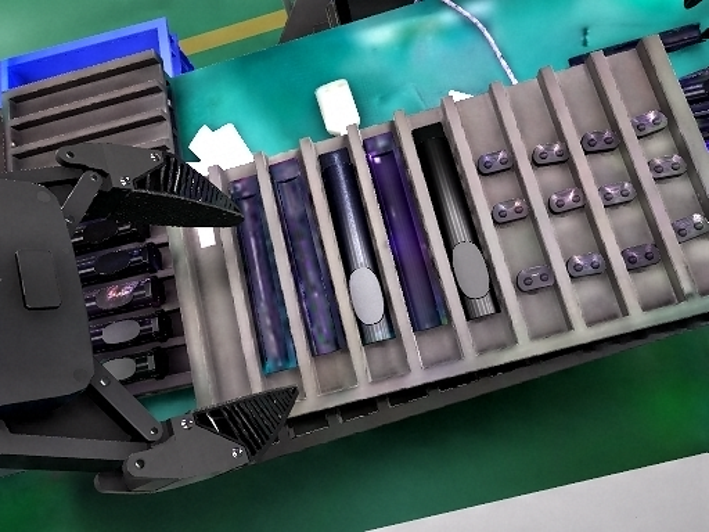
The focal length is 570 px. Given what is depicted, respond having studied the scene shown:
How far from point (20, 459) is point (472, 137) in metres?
0.30

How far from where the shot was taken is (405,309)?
1.121 ft

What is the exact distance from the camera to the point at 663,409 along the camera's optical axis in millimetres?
497

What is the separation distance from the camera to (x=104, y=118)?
1.895 ft

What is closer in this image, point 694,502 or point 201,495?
point 694,502

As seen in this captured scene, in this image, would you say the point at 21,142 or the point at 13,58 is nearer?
the point at 21,142

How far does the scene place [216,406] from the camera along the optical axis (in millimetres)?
230

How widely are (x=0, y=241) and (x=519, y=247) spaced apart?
27.4cm

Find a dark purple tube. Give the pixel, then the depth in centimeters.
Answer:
[324,334], 35.2 centimeters

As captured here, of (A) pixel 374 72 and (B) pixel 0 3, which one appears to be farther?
(B) pixel 0 3

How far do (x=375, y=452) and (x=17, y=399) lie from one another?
397 mm

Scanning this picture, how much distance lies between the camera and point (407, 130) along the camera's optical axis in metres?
0.36

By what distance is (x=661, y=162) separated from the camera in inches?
13.48

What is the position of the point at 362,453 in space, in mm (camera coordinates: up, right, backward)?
(-174, 7, -523)

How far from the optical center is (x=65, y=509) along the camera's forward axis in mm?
549

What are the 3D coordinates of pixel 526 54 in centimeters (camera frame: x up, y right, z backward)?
(21.9, 17.9, -58.7)

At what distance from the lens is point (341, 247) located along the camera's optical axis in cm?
36.2

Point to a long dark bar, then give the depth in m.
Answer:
[409,252], 0.355 m

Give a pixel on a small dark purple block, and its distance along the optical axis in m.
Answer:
(640, 255), 0.333 m

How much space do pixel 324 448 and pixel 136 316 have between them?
0.691 feet
